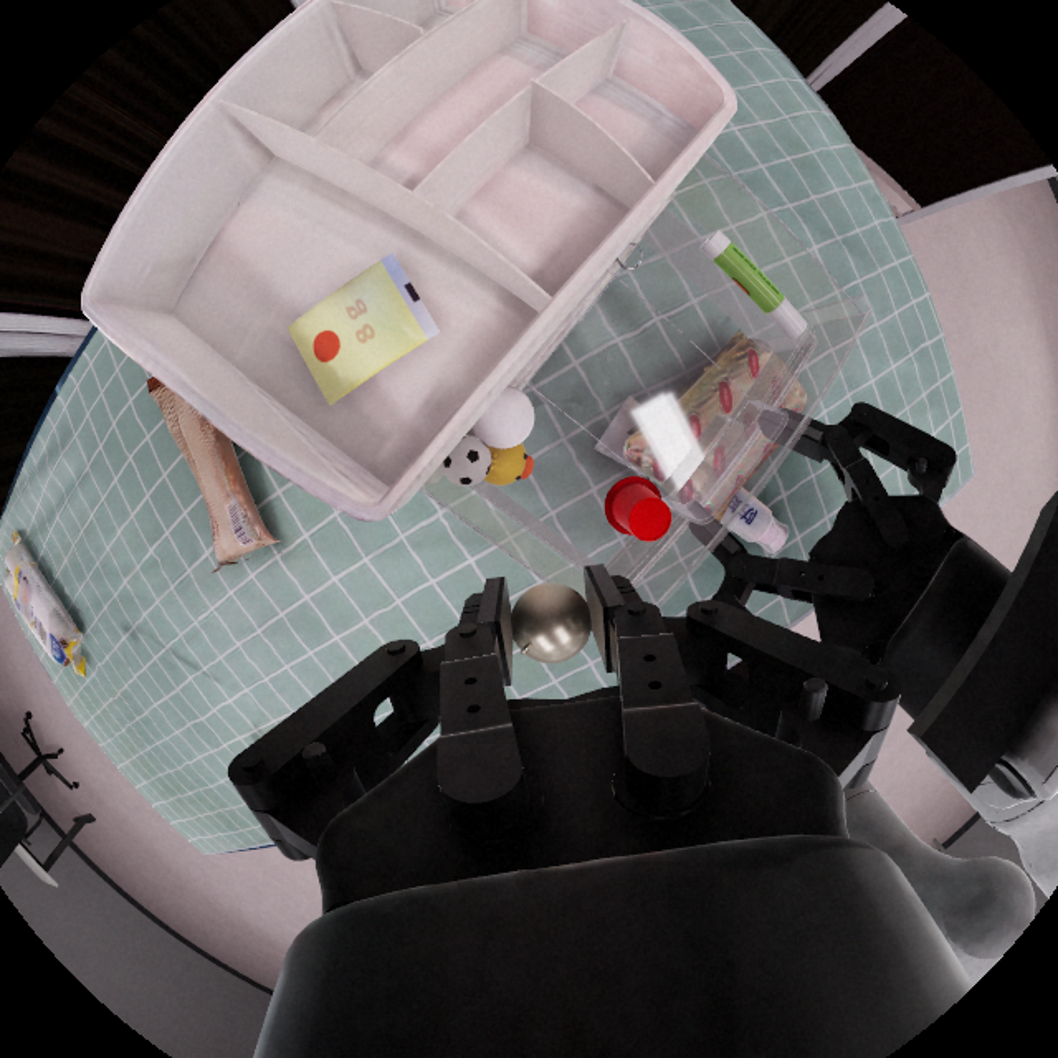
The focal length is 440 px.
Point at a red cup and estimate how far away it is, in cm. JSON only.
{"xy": [629, 509], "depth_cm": 19.4}
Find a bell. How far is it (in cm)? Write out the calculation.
Location: (559, 630)
Opposite edges: (551, 581), (551, 662)
Span in the image = 662 − 581 = 81 px
Real span ≈ 2.8 cm
Depth = focal length × real span / span in the image = 440 × 2.8 / 81 = 15.2 cm
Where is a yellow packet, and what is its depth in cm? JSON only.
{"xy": [336, 346], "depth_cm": 13.9}
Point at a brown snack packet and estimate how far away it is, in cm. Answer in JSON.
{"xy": [210, 465], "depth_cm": 30.0}
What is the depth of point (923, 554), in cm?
13.1
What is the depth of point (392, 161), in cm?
12.8
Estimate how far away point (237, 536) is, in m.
0.323
